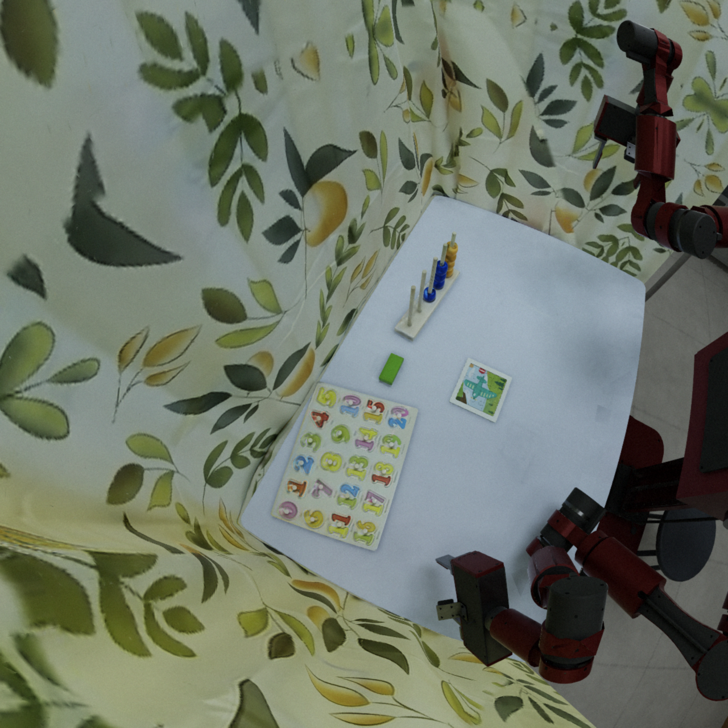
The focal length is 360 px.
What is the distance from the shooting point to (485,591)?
376 mm

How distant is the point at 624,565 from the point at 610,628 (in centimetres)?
130.8

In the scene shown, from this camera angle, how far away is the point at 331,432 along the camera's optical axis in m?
0.696

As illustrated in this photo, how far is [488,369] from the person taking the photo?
728 mm

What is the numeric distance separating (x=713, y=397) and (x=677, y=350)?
155.1 cm

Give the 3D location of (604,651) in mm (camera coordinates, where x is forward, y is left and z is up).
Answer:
(981, -1063, -1272)

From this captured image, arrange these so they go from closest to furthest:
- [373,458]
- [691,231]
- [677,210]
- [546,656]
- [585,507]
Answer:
[546,656] < [691,231] < [677,210] < [585,507] < [373,458]

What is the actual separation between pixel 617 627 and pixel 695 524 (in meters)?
0.673

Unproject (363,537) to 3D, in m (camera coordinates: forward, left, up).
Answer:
(0.618, 0.001, -0.322)

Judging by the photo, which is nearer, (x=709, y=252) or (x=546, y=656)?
(x=546, y=656)

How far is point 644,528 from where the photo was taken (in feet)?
2.934

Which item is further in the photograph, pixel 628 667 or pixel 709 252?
pixel 628 667

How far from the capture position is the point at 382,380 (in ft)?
2.399

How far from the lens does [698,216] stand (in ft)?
1.012

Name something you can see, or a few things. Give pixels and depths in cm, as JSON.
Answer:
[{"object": "number peg puzzle board", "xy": [351, 449], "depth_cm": 68.2}, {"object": "jigsaw puzzle board", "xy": [494, 417], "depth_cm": 69.0}, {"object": "wooden peg stand", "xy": [404, 326], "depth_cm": 76.2}]

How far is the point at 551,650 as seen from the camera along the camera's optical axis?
0.231 m

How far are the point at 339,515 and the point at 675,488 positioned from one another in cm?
92.9

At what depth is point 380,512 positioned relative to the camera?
2.081ft
